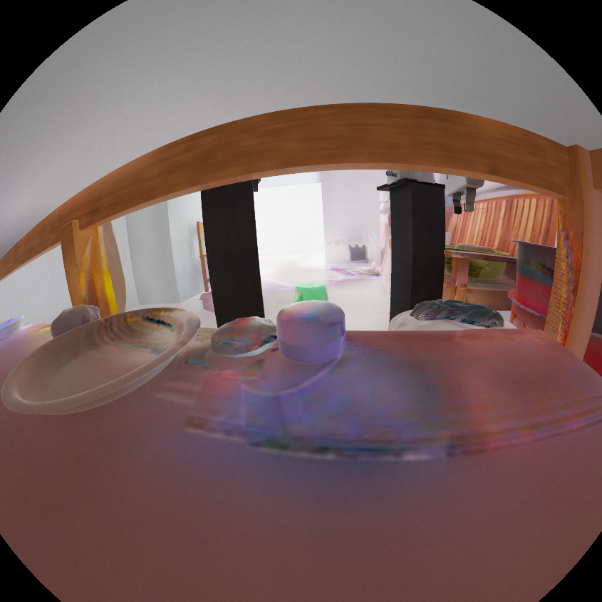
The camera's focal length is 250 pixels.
front-most of the mottled container at column 257, row 331, the round tin at column 303, row 340: The round tin.
camera range to the pale lavender dish at column 14, row 324: 15.3 in.
the mottled container at column 257, row 331 ↔ the large shallow dish at column 123, row 357 distance: 6.5 in.
range to the dark crumpled cloth at column 449, row 313: 18.4 in.
